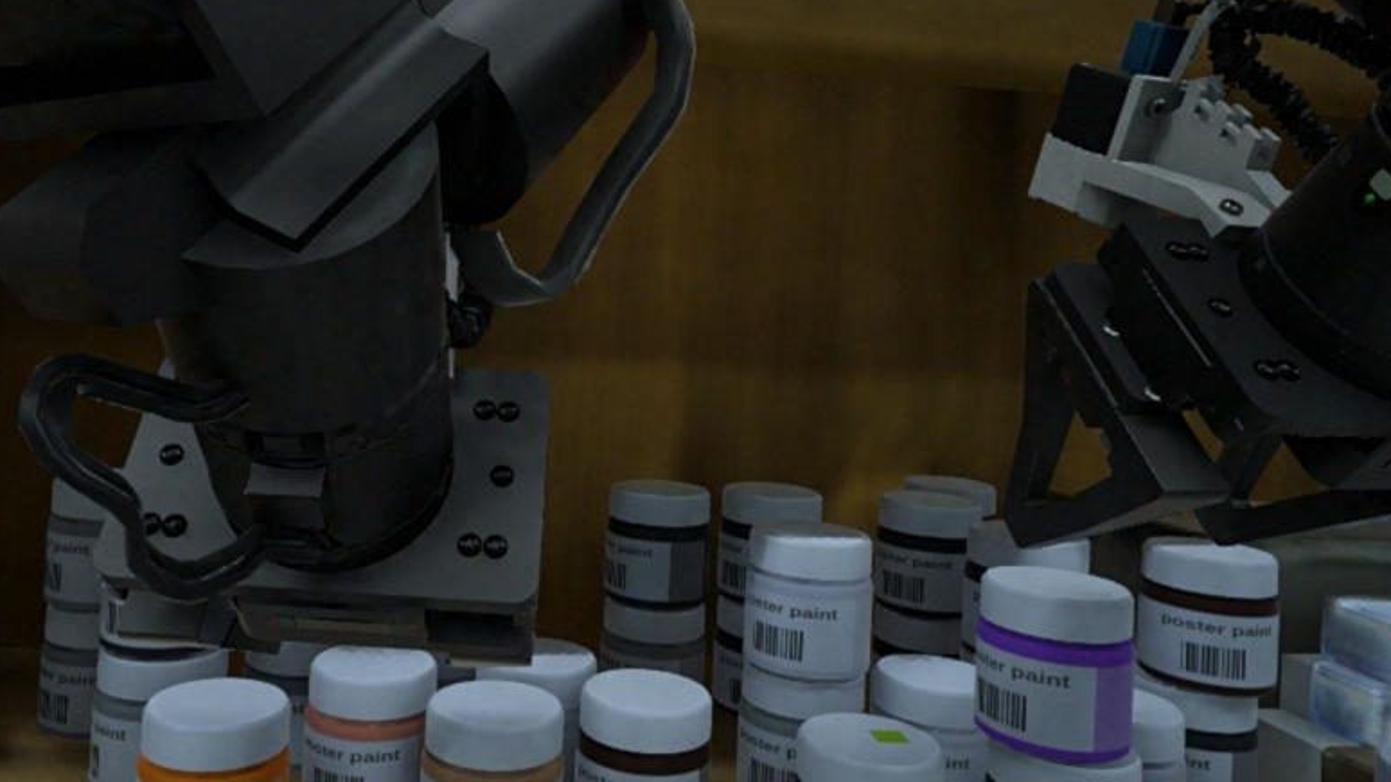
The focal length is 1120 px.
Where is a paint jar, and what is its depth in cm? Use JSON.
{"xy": [676, 570], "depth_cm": 50.1}
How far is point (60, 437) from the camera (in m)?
0.17
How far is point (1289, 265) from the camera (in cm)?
26.3
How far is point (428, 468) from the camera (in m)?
0.25
